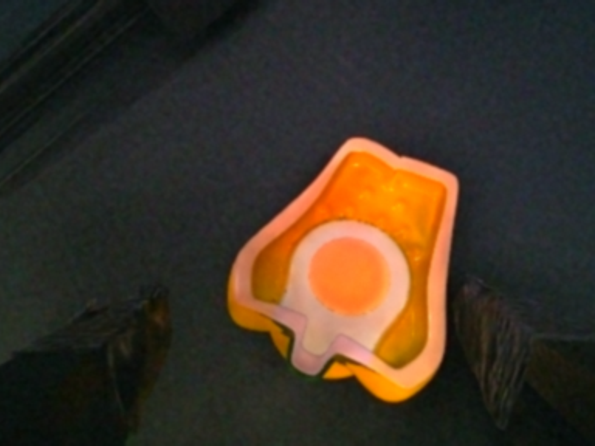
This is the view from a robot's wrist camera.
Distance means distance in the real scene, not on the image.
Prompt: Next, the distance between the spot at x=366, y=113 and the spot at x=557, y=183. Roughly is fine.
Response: 6 centimeters

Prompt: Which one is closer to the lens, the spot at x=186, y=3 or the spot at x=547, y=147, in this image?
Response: The spot at x=547, y=147

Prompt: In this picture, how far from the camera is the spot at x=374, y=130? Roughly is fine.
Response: 13 centimeters

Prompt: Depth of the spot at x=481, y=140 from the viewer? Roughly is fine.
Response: 12 centimeters

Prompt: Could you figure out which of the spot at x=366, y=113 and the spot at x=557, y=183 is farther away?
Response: The spot at x=366, y=113

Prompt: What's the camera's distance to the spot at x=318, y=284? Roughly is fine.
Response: 9 centimeters

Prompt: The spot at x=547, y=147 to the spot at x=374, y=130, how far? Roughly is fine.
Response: 5 centimeters

